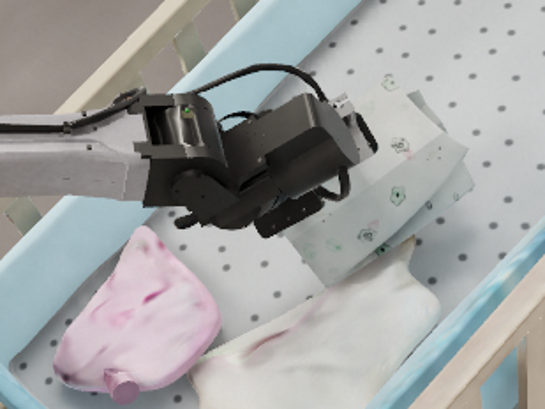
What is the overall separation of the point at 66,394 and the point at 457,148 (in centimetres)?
47.9

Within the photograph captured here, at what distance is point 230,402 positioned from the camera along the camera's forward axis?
3.409 ft

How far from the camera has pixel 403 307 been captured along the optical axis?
40.99 inches

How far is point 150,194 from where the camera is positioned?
2.629 ft

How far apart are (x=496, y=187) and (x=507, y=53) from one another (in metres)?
0.184

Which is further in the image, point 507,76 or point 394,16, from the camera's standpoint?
point 394,16

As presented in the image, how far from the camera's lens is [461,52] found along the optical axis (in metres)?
1.270

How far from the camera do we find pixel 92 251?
117.2 cm

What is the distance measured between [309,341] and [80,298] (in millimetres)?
290

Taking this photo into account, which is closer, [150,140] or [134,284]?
[150,140]

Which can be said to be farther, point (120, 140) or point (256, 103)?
point (256, 103)

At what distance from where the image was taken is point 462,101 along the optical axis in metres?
1.228

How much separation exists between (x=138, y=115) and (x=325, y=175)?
0.505 feet

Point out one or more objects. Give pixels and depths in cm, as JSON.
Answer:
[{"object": "pink baby garment", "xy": [171, 307], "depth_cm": 109.3}]

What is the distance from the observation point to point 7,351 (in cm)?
114.1

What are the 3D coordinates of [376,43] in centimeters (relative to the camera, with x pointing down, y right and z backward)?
(-19.2, 12.2, -130.5)

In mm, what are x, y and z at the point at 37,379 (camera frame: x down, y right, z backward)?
(194, -258, -1133)

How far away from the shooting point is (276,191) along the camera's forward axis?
84.0 cm
